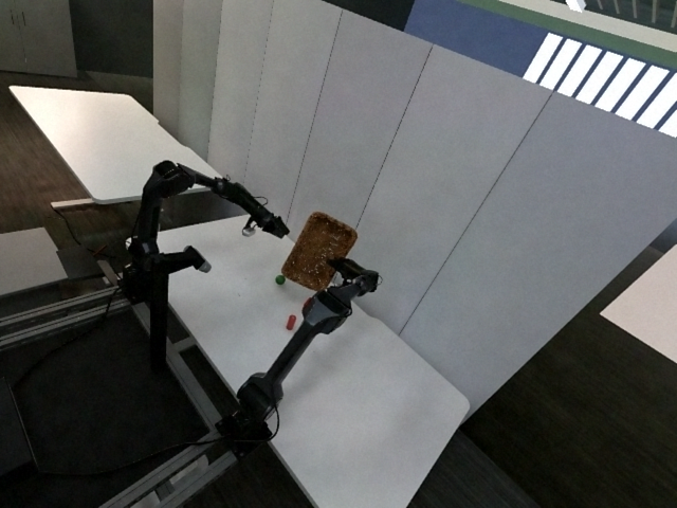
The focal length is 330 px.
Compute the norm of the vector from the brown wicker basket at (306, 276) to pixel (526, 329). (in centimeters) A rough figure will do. ~79 cm
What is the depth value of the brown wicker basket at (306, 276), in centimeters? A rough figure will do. Roughly 132 cm.
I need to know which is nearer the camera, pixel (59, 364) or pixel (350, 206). Should be pixel (59, 364).
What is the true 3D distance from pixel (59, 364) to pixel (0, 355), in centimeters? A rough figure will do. My estimate is 14 cm.
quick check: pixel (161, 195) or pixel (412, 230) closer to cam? Going with pixel (161, 195).
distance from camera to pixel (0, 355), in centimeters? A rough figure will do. It's about 88 cm away.
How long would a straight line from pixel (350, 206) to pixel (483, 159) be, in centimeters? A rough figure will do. Straight line: 58 cm.
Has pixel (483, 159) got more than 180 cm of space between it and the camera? no
